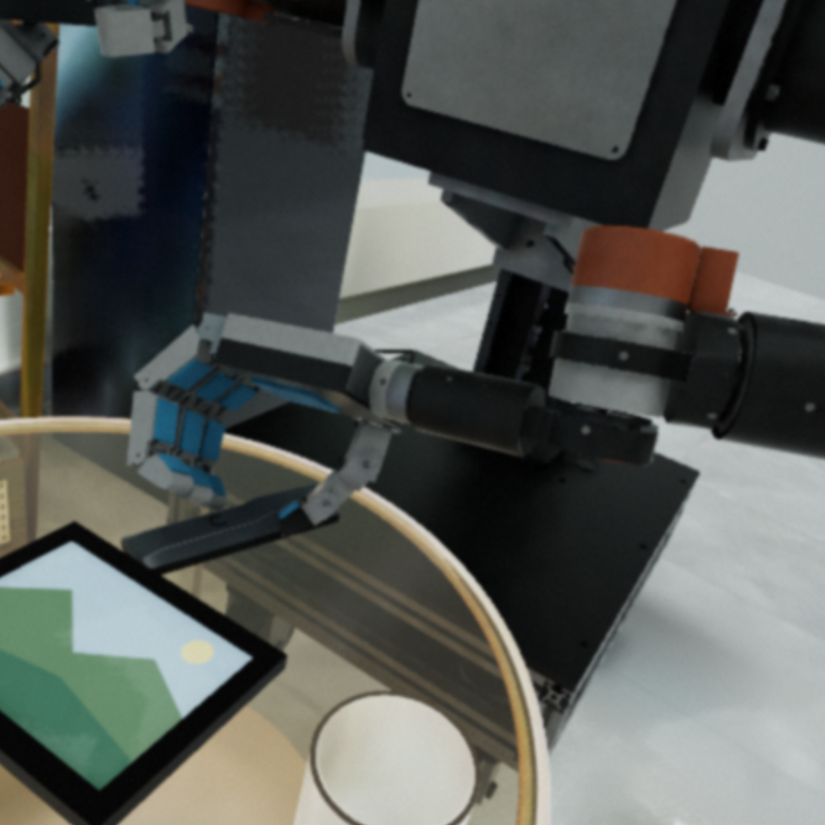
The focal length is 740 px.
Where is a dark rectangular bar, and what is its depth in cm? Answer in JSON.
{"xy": [260, 528], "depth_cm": 60.0}
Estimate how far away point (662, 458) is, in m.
1.131
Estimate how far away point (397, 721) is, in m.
0.379
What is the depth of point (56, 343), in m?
1.380
